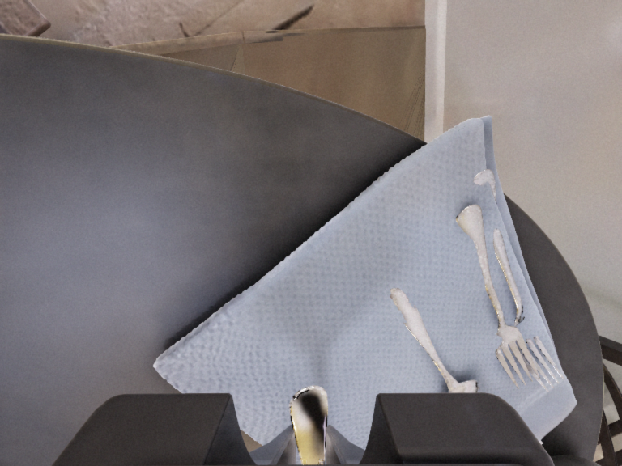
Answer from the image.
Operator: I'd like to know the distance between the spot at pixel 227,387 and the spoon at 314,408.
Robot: approx 6.8 centimeters
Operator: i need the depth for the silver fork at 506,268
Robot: Roughly 21.1 centimeters from the viewpoint.
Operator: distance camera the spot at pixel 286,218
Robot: Looks like 16.7 centimeters.
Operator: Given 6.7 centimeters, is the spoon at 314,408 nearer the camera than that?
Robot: No.
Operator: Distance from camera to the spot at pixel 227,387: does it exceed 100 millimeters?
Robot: Yes.
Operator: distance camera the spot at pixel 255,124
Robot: Looks like 14.8 centimeters.
